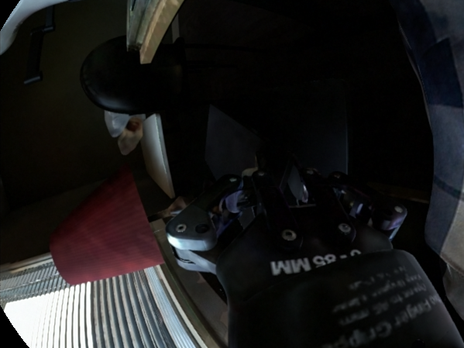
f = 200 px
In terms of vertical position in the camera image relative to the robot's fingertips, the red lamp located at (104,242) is further down.
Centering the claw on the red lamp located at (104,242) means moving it 10 in left and 6 in down.
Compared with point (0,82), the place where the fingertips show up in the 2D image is lower.
